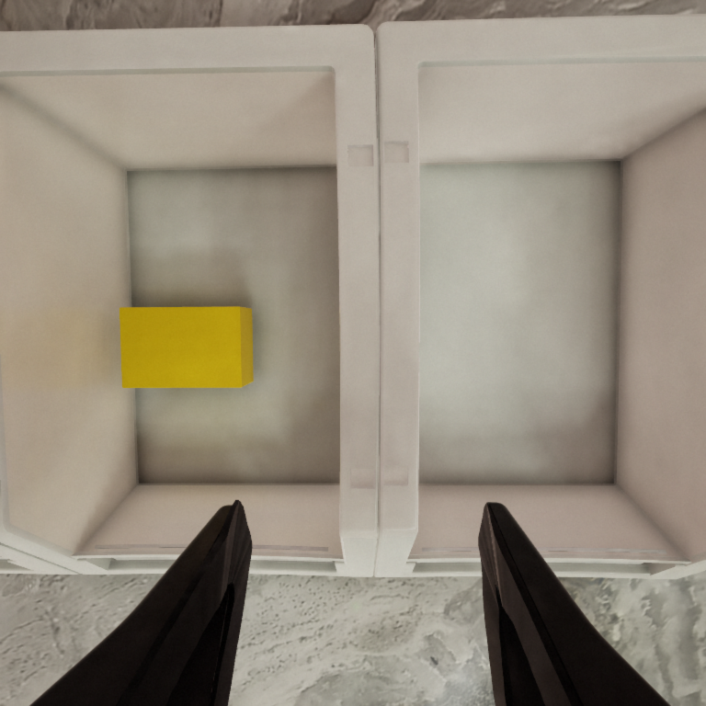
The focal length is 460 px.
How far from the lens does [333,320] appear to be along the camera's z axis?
0.670 ft

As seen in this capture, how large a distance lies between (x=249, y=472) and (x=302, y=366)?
0.054m

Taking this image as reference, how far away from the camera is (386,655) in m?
0.216

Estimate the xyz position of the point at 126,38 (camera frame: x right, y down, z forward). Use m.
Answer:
(-0.061, -0.085, 0.125)

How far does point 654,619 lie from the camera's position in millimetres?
211

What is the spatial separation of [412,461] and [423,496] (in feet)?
0.257

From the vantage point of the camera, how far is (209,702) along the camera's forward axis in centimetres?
8.4

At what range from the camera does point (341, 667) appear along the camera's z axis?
0.217m

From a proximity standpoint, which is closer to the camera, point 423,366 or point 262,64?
point 262,64

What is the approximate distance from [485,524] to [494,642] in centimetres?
2.1

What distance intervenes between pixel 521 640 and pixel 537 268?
0.161 meters

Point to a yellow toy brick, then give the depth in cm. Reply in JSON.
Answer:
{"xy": [223, 352], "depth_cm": 18.2}

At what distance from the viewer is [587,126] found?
16.4 centimetres

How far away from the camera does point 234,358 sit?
18.2cm

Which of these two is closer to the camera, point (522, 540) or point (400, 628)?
point (522, 540)

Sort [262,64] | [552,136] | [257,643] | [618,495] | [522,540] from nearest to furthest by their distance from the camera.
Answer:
[522,540], [262,64], [552,136], [618,495], [257,643]

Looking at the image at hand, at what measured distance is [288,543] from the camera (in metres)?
0.169

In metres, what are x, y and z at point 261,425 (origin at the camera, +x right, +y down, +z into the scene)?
(-0.041, 0.032, 0.208)
